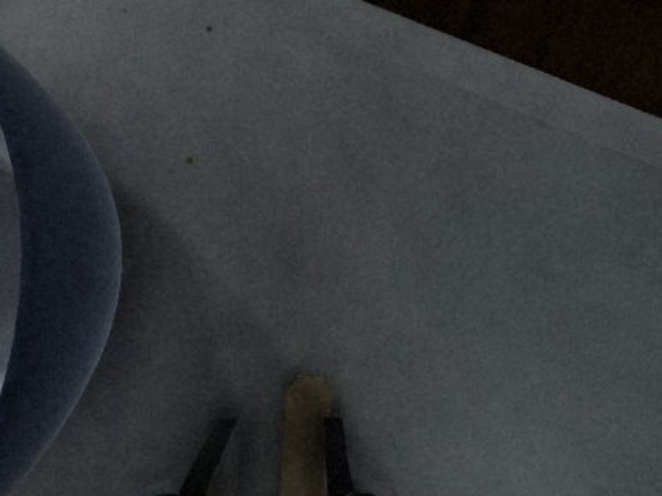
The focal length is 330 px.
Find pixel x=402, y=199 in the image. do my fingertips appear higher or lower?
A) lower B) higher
A
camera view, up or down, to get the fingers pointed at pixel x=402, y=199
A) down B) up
B
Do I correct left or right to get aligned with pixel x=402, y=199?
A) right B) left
A
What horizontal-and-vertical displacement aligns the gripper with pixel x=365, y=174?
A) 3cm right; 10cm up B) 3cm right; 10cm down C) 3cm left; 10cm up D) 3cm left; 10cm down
A
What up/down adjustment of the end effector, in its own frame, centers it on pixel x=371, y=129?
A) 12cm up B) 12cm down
A
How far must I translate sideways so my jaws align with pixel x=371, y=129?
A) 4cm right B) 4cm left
A
